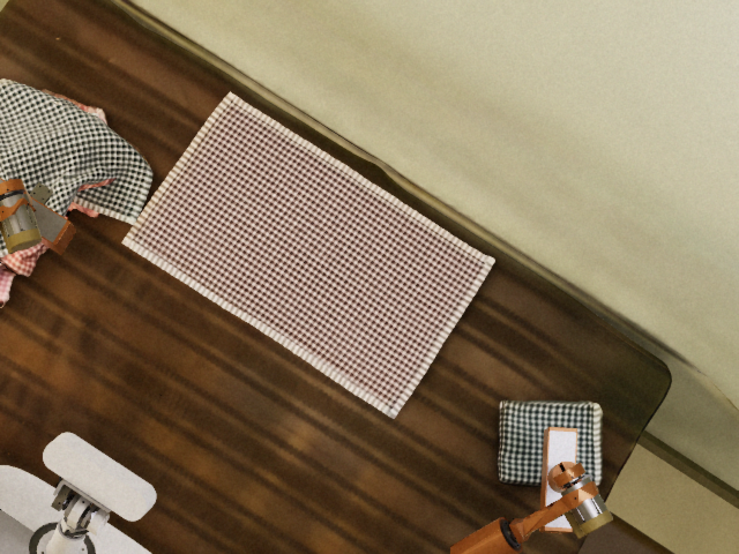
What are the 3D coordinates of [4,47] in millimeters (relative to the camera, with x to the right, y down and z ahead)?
(-588, -369, 4556)

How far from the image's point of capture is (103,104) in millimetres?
4542

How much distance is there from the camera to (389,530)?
4409mm

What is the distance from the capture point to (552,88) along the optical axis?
3718mm

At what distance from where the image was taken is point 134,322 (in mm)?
4466

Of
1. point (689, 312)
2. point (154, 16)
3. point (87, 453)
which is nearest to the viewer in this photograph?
point (87, 453)

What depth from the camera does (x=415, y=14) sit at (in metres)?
3.79

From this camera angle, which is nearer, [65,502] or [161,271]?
[65,502]

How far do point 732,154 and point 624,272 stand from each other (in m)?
0.78

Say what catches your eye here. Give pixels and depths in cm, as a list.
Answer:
- checked towel [356,264]: 449.6 cm

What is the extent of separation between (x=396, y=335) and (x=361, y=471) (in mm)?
224

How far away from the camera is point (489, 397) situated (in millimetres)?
4461

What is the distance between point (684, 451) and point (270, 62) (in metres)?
1.17

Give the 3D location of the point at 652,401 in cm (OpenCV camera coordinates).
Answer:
(44.7, 19.6, 447.0)

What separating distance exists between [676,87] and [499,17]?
281 millimetres

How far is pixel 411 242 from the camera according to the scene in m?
4.51

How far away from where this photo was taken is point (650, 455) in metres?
5.18

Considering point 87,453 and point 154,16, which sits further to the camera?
point 154,16
